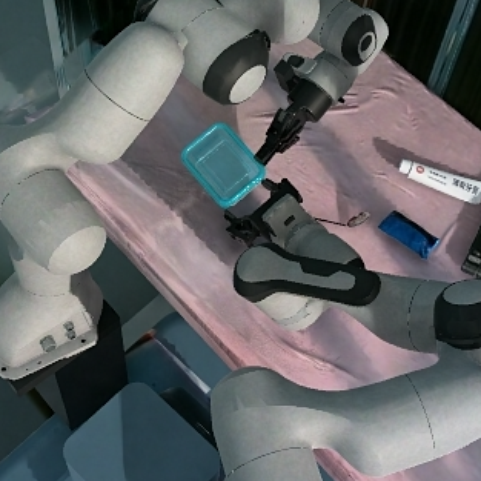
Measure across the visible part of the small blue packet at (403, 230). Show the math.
Physical size ~ 10.5 cm
Opposite edges: (385, 218), (431, 249)
Size in pixels = sqrt((431 - 385)**2 + (249 - 218)**2) = 55 px
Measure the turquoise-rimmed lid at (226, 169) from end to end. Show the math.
Physical size ~ 14.3 cm
Opposite edges: (199, 137), (247, 193)
Size in pixels = sqrt((247 - 199)**2 + (193 - 137)**2) = 74 px
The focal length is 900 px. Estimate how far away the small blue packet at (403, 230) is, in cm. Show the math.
Depth = focal length * physical size / size in pixels = 900 * 10.5 / 55 = 171.8 cm
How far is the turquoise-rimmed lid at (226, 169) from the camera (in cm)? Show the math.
Depth = focal length * physical size / size in pixels = 900 * 14.3 / 74 = 173.9 cm
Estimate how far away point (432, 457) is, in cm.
109.9
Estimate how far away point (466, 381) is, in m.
1.102
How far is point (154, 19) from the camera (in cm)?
124.0
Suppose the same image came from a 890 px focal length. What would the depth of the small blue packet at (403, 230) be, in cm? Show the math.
Depth = focal length * physical size / size in pixels = 890 * 10.5 / 55 = 169.9 cm
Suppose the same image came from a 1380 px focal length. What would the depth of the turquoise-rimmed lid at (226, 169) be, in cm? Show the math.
Depth = focal length * physical size / size in pixels = 1380 * 14.3 / 74 = 266.7 cm
